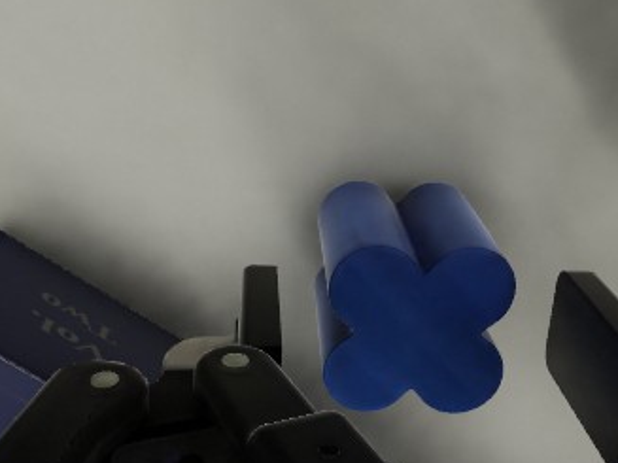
If you measured from the camera, would the blue block near x=386, y=280 or pixel x=446, y=163 be closer?
The blue block near x=386, y=280.
Depth to pixel x=507, y=135, please.
190 mm.
Find the distance between pixel x=375, y=223 and the blue block near x=386, y=280.
14 mm.
How far does the camera sit from pixel x=138, y=352?
187 mm.
I want to know how far pixel x=490, y=123 is from the camera.
189 mm.
Determine whether pixel x=375, y=223 is located at a distance greater than 110 mm from the camera. Reply YES or NO.
YES.
How far away from the viewer does pixel x=201, y=261 sit?
198 mm.
